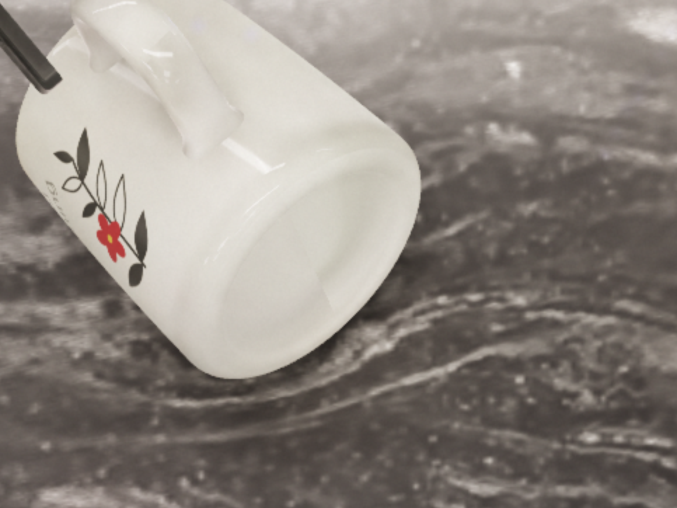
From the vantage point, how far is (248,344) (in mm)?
942

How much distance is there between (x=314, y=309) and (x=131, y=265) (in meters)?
0.067

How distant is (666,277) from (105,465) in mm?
200

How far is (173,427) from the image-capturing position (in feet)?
3.210

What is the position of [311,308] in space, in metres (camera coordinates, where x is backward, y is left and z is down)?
(-0.955, 0.009, 0.018)

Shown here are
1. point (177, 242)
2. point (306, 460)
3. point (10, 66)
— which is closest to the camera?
point (177, 242)

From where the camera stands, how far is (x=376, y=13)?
1.032 metres

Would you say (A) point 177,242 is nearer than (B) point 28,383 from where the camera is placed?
Yes

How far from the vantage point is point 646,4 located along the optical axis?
1013 mm

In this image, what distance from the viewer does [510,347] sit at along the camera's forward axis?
3.176ft

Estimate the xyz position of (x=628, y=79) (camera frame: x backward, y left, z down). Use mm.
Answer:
(-1002, -101, -61)

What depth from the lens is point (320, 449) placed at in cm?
96.5

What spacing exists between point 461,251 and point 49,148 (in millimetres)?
147

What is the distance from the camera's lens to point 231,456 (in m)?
0.970

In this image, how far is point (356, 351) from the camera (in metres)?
0.978

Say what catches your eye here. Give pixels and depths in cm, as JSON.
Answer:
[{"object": "white mug", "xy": [268, 185], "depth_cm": 89.6}]

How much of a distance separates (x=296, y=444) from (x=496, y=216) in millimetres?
105
